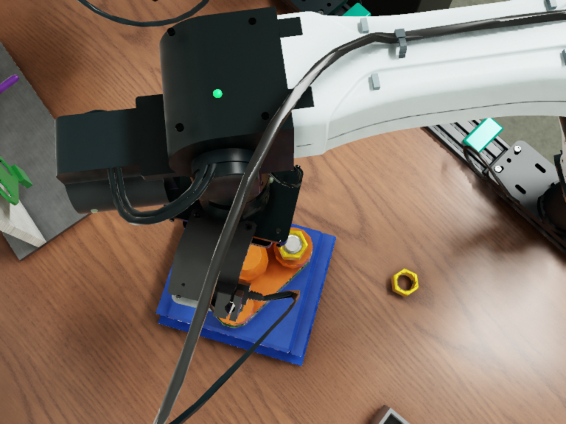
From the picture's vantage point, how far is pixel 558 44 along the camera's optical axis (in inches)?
10.18

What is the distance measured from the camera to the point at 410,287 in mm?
682

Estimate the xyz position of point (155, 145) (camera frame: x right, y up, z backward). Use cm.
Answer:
(-7.3, 3.8, -31.0)

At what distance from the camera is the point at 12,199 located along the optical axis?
0.566m

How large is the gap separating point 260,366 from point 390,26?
0.489 metres

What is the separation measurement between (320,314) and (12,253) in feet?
1.327

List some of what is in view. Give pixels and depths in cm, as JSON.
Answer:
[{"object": "green gasket", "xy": [12, 182], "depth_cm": 61.2}, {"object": "hexagonal nut", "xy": [298, 256], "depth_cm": 57.4}]

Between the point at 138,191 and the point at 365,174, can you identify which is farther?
the point at 365,174

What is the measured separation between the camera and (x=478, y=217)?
2.312 ft

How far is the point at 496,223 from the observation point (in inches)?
27.65

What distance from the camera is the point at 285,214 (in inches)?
16.91

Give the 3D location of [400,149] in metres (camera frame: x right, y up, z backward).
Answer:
(0.159, 0.085, -0.730)

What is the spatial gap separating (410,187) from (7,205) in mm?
503

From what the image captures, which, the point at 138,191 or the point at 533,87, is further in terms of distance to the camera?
the point at 138,191

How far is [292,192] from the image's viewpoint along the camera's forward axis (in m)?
0.435

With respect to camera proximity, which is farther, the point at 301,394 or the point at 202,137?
the point at 301,394

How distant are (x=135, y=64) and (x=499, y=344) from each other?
0.613 meters

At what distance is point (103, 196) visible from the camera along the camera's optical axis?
33.0cm
